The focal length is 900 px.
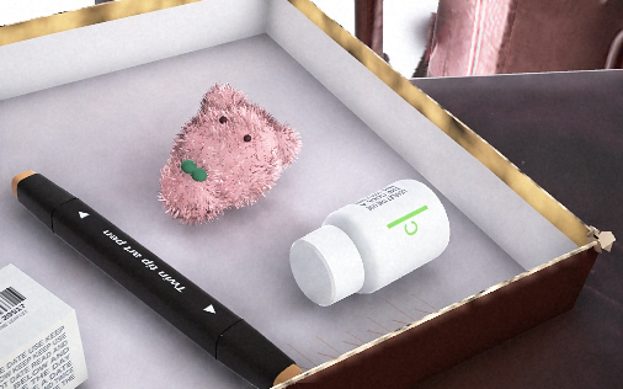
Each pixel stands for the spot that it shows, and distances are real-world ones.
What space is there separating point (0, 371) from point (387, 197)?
0.147 metres

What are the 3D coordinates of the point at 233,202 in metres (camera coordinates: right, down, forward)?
(-0.032, 0.003, 0.363)

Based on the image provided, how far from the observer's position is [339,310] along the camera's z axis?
33.3 centimetres

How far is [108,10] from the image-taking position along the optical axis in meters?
0.434

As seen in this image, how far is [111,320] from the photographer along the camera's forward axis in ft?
1.063

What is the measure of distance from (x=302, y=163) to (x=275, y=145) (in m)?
0.036

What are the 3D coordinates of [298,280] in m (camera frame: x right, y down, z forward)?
(-0.005, 0.031, 0.330)

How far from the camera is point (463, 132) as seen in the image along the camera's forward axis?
36.8 cm

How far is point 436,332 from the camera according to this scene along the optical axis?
29.3 centimetres

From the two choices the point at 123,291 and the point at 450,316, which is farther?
the point at 123,291

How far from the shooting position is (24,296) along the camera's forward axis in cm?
28.4

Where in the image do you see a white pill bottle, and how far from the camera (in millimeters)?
[358, 248], 319 millimeters

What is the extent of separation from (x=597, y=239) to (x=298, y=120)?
0.161 m

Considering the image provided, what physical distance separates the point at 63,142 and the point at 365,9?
0.485 meters

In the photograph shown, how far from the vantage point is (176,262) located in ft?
1.143

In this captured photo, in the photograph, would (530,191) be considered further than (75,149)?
No

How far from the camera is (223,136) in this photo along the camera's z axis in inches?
13.97

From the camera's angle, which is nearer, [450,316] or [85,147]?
[450,316]

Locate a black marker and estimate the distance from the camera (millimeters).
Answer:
[101, 233], 336 millimeters
